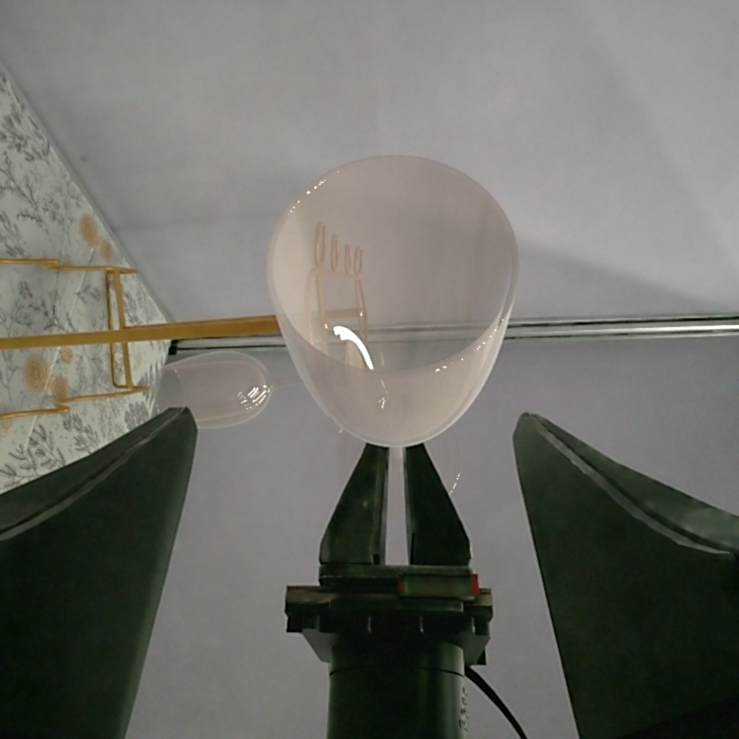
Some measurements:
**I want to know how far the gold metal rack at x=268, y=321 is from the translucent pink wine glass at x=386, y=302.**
256 millimeters

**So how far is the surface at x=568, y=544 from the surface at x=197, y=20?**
617 millimeters

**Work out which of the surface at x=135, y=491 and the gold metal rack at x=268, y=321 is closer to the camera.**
the surface at x=135, y=491

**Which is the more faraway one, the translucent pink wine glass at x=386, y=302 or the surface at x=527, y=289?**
the surface at x=527, y=289

